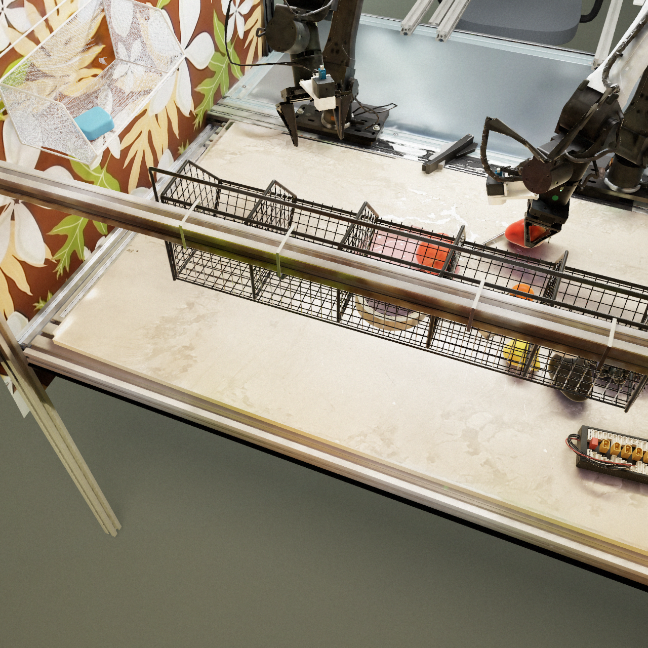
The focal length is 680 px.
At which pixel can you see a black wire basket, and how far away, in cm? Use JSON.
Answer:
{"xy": [552, 281], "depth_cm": 76.1}

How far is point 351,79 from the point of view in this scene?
1.39 metres

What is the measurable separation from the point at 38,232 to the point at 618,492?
100.6 centimetres

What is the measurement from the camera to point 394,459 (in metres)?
0.98

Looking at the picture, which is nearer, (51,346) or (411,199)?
(51,346)

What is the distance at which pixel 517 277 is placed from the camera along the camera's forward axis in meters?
1.22

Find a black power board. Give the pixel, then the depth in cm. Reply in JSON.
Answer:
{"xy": [632, 460], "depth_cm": 96.9}

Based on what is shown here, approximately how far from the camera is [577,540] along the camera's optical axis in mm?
929

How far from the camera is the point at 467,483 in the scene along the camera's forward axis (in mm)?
960

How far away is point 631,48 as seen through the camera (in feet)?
3.38

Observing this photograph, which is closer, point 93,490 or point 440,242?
point 440,242

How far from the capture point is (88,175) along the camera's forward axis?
1.24 meters

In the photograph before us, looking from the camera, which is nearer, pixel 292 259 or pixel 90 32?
pixel 292 259

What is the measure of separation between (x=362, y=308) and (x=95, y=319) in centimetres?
59.4

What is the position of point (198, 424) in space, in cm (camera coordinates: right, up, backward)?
(-20.0, -16.0, -108.3)

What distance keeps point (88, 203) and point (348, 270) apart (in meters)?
0.31

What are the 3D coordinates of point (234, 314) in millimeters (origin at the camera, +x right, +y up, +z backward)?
(-155, 16, -1171)

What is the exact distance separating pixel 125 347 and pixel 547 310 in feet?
2.38

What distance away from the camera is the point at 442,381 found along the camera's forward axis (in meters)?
1.07
